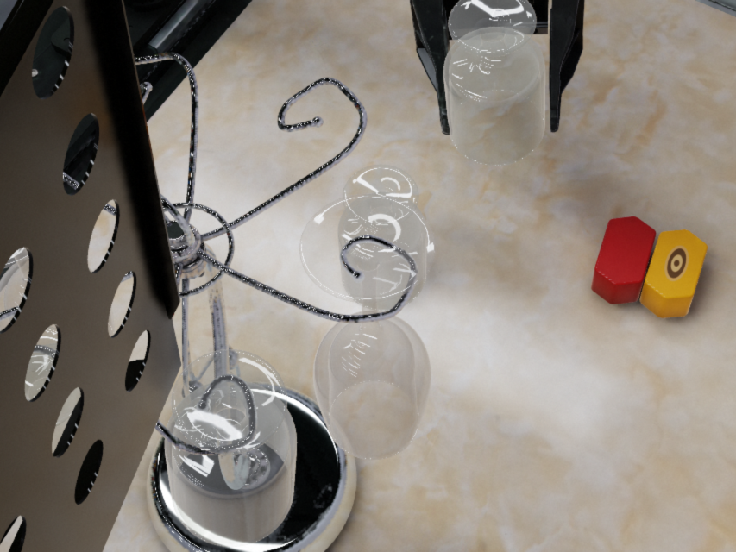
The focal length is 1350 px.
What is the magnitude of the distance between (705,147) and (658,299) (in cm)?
17.3

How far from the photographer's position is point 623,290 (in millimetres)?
1039

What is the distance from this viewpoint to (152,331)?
1.580 ft

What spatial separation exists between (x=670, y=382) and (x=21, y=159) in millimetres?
776

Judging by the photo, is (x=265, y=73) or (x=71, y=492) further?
(x=265, y=73)

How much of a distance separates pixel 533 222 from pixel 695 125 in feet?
0.566

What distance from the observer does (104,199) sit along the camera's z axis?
389mm

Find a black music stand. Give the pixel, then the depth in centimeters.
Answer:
(118, 404), 46.6 centimeters

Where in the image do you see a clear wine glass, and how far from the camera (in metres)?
[508, 68], 0.881 metres

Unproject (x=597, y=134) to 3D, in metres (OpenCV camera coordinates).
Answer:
(0.195, -0.121, 1.144)

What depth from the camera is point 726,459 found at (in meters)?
0.989

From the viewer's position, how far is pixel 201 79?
1.190 meters

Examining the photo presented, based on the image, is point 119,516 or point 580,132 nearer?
point 119,516

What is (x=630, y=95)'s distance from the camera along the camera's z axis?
116.4 cm

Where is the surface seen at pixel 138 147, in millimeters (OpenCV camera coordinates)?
(-68, -38, 397)

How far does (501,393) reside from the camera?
102.3 centimetres

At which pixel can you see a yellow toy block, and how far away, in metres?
(662, 297), 1.025 metres

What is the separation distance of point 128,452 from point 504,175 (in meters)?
0.677

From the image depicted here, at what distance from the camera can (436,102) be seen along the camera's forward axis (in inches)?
45.98
